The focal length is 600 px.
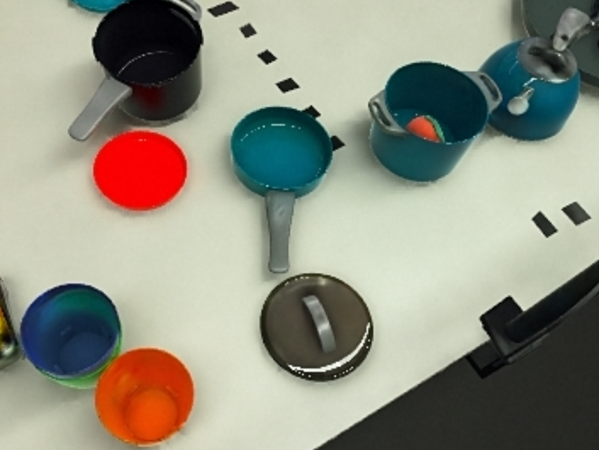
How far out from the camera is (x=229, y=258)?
0.620 m

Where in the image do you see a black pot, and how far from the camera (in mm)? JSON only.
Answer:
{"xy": [141, 65], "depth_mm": 716}

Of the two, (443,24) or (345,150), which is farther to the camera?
(443,24)

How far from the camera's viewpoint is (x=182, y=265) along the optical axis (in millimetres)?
607

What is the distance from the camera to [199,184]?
0.659 m

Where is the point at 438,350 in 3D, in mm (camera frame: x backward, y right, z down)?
(-605, 138, 126)

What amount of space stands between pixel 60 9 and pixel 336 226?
451 mm

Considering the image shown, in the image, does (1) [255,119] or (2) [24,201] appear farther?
(1) [255,119]

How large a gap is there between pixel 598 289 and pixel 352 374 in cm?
22.5

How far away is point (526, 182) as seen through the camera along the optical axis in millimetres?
728

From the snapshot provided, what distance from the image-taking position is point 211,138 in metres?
0.692

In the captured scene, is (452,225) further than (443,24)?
No

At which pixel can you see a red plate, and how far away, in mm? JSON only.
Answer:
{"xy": [121, 163], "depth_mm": 654}

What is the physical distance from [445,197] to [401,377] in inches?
8.78

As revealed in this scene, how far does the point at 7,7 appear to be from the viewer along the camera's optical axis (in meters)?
0.745

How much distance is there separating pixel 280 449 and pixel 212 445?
62mm

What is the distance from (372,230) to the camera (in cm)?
66.4

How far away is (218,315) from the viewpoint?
587 millimetres

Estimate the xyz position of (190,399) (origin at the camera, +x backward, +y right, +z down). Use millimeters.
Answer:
(-474, -89, 142)

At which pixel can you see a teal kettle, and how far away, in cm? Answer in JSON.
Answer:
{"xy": [520, 92], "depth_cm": 72.0}
